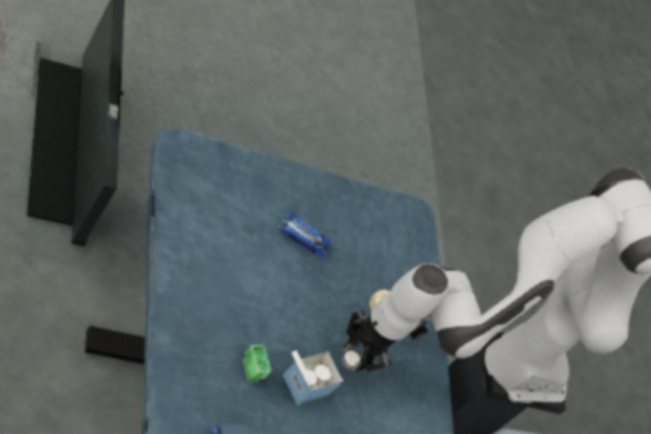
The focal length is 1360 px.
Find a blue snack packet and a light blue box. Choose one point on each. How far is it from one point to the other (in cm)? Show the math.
Blue snack packet: pixel (303, 230), depth ≈ 307.9 cm
Light blue box: pixel (293, 380), depth ≈ 287.0 cm
Difference across the image ≈ 33.0 cm
Depth difference = 307.9 - 287.0 = 20.9 cm
Total distance = √(difference across the image² + depth difference²) = √(33.0² + 20.9²) = 39.1 cm
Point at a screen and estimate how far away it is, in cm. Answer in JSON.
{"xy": [60, 191], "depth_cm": 378.7}
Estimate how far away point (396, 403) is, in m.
3.01
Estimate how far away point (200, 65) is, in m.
4.29
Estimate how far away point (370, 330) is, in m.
2.76
